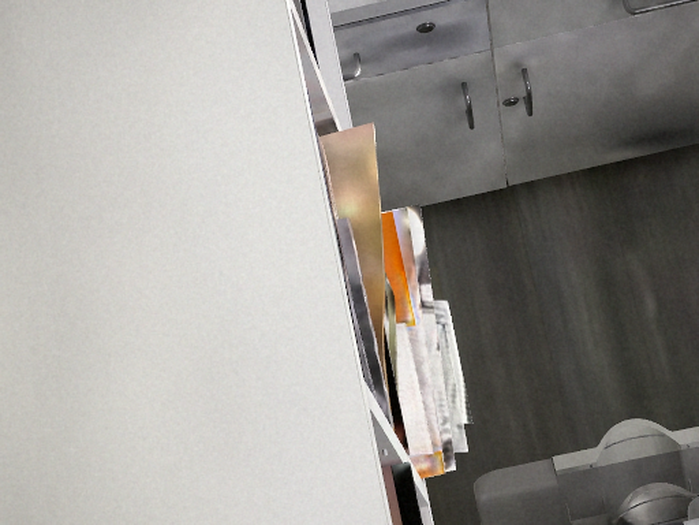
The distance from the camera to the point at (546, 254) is 2.77 m.
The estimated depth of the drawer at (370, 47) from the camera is 2.11 m.
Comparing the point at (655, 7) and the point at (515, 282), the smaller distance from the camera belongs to the point at (655, 7).
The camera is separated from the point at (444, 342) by 1.32 m.
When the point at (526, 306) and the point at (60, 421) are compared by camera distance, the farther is the point at (526, 306).
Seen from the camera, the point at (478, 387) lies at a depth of 2.73 m.
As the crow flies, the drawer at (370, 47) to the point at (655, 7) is 0.36 m.
